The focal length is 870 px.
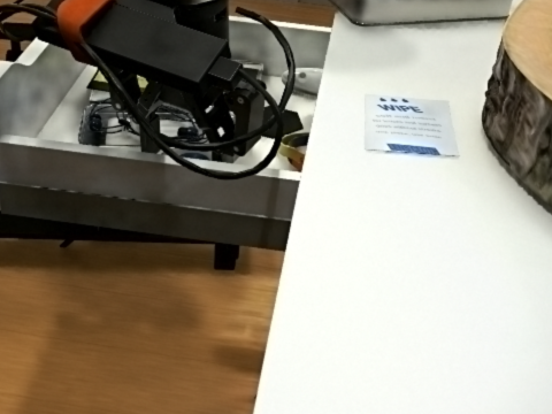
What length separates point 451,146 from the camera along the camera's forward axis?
55.8cm

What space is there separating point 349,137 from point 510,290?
0.166 m

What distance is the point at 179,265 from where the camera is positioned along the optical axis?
1.650 metres

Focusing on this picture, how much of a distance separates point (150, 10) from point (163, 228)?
189 millimetres

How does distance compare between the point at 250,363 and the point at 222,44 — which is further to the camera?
the point at 250,363

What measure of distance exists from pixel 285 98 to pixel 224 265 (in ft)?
3.383

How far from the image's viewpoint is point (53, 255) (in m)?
1.641

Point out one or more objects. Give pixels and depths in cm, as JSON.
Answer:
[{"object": "small white rectangle", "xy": [403, 121], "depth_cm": 58.0}]

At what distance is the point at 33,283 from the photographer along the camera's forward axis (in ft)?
5.145

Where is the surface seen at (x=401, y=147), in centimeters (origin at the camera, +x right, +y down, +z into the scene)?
(8.0, -3.8, 55.1)

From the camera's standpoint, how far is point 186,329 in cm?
150.0

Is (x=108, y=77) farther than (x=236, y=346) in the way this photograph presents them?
No

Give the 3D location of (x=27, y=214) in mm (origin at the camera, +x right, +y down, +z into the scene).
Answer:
(-208, 6, 721)

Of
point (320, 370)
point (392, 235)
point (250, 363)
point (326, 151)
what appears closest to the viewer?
point (320, 370)

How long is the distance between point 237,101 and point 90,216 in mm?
159

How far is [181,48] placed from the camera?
0.576 metres

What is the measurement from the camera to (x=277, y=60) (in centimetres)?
95.5

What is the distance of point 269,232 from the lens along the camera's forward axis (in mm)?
702
